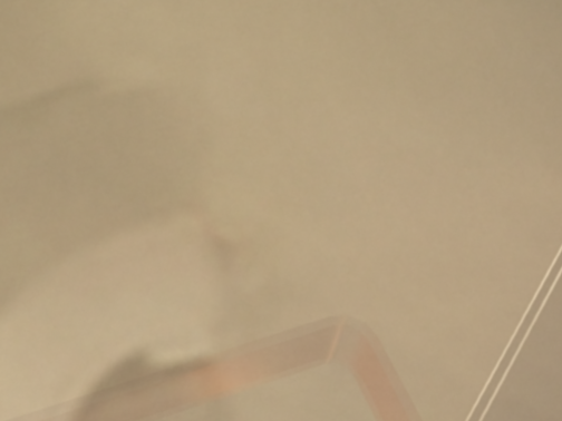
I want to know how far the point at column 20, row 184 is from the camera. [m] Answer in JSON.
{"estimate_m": 0.118}

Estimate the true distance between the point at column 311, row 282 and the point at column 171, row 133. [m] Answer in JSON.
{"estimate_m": 0.032}

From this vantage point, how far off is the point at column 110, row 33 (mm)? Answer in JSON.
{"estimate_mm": 138}

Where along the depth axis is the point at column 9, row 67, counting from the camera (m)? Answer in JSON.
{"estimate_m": 0.132}

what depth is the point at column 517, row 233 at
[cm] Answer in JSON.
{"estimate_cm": 11.9}

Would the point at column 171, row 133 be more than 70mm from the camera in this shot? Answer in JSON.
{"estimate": true}

